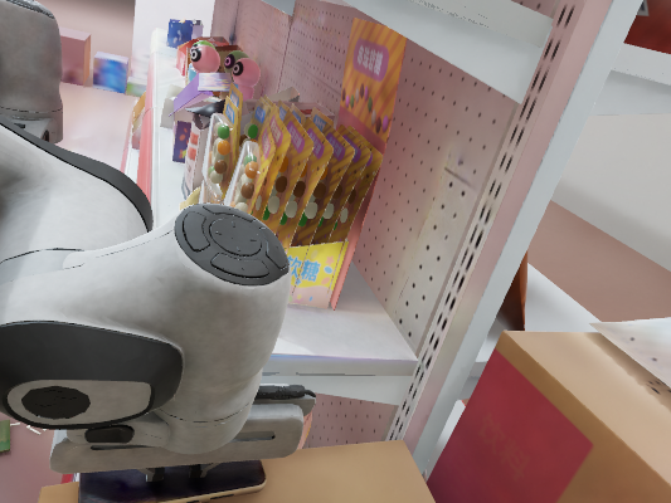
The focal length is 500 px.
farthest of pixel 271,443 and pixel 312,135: Pixel 312,135
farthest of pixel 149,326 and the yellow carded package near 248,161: The yellow carded package near 248,161
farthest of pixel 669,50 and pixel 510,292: Pixel 510,292
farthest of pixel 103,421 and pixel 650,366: Pixel 650,366
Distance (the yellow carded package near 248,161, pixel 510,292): 33.6 centimeters
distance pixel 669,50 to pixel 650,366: 31.1 centimeters
